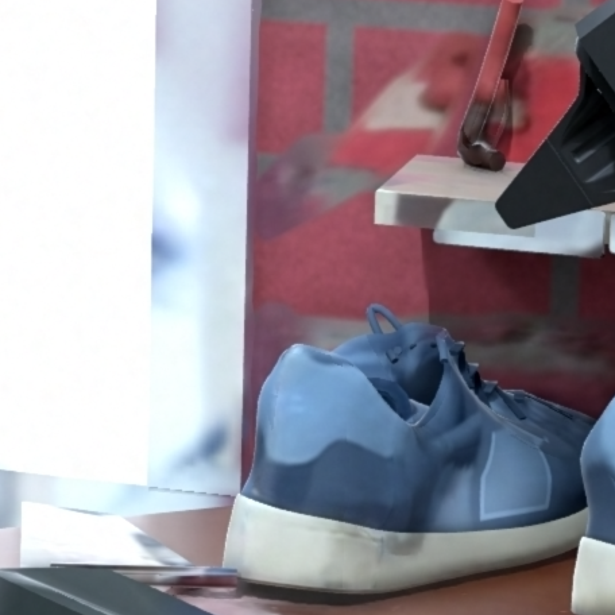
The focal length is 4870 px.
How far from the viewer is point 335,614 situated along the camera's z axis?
2.296 m

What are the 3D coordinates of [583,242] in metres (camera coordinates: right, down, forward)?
(0.135, -0.032, 2.379)

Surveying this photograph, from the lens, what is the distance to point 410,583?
2.347 meters

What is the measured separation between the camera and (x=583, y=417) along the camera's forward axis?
2.504m

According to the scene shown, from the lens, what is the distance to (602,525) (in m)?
2.267

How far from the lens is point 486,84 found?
2529 mm

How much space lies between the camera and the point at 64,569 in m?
2.026

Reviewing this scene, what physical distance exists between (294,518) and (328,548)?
21 millimetres

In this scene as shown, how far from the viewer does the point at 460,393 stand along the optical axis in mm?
2386

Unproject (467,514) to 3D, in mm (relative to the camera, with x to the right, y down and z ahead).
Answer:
(78, 101, 2384)

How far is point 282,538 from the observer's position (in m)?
2.306

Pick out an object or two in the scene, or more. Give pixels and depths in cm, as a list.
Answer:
- blue sneaker (480, 484): 239.2 cm
